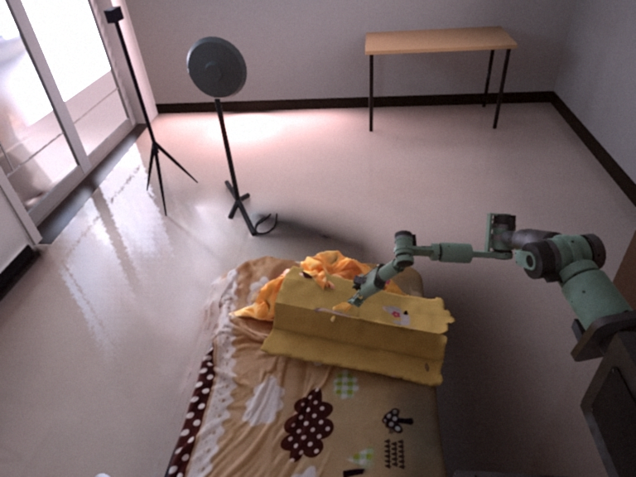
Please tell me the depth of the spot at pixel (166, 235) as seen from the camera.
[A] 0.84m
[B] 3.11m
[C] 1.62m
B
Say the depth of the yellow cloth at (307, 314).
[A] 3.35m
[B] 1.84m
B
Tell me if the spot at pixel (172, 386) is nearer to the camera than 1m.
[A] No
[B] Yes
A
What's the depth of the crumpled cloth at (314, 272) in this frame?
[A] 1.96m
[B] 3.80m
A
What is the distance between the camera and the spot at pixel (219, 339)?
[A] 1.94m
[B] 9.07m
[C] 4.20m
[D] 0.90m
A
